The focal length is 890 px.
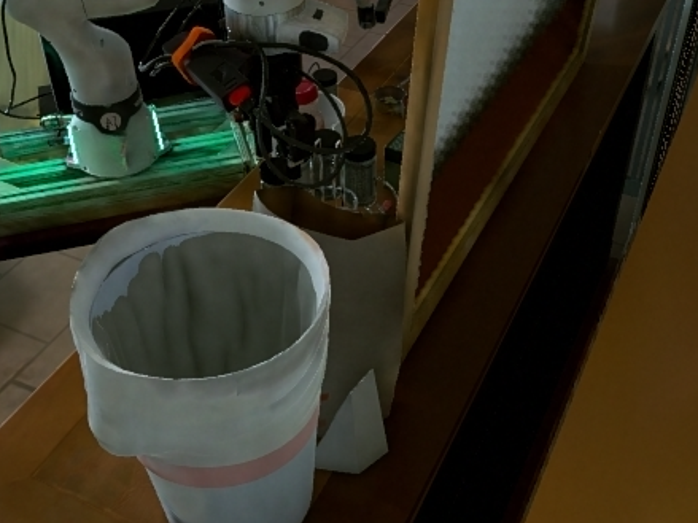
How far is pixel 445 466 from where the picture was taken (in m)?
1.187

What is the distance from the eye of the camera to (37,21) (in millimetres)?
1395

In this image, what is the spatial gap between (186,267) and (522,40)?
0.583 metres

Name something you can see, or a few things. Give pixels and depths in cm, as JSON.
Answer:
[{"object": "bin", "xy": [169, 333], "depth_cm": 94.1}]

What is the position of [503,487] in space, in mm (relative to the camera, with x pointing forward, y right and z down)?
(1832, 316, 461)

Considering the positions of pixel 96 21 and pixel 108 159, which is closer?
pixel 108 159

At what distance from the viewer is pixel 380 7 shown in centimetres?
169.5

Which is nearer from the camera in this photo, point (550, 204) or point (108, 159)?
point (550, 204)

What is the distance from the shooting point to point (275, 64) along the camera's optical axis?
0.960m

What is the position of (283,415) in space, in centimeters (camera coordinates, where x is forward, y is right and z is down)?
(80.2, -5.8, 13.8)

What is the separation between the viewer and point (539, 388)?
6.338ft

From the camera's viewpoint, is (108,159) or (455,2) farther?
(108,159)

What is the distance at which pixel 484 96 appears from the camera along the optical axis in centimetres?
110.9

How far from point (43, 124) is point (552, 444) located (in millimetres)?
1312

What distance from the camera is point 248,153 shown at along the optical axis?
166.6 cm

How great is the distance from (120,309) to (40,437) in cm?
31.3

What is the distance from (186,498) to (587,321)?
1.774m

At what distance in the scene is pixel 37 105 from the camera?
185.5 cm
